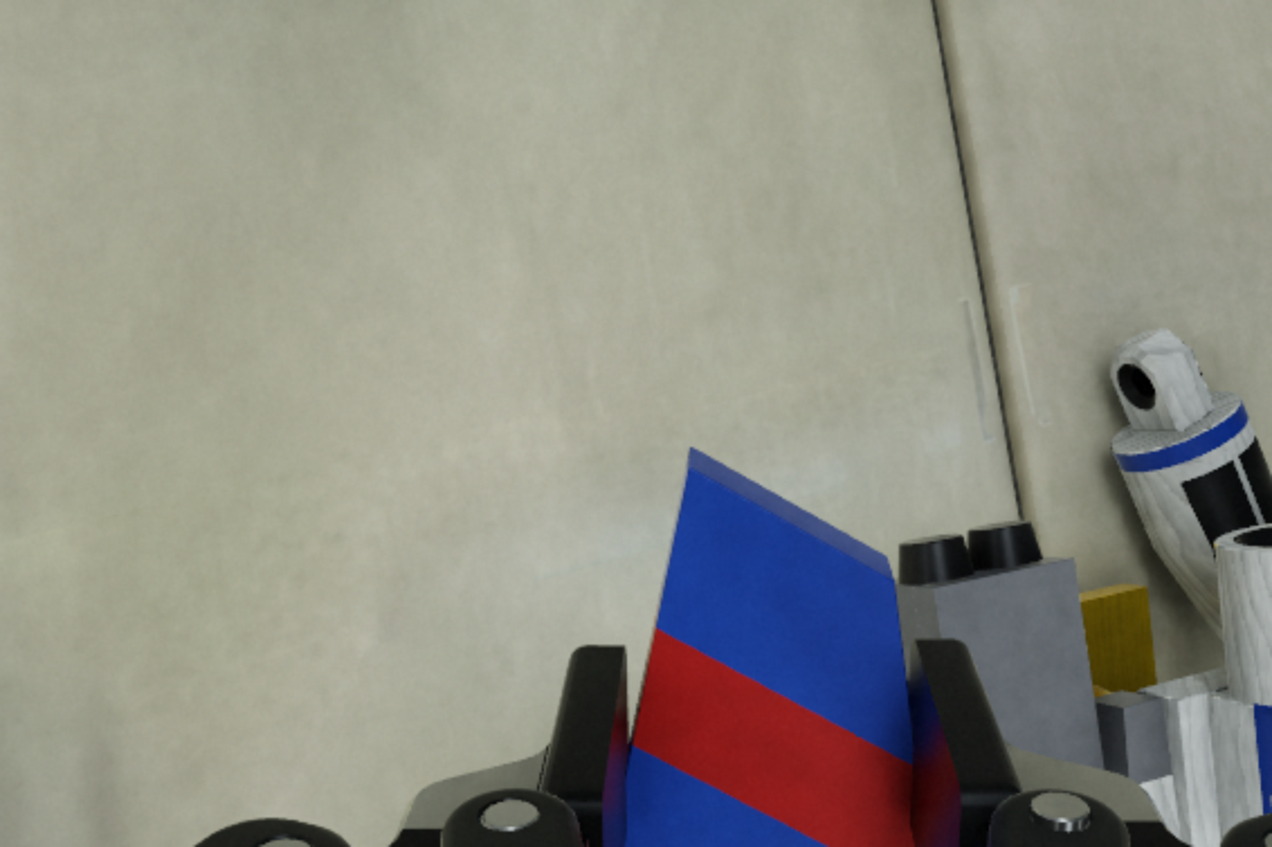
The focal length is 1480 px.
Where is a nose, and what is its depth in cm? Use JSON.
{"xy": [1163, 389], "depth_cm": 38.7}
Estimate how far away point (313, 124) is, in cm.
32.7
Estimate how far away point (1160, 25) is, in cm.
41.2
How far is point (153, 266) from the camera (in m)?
0.316
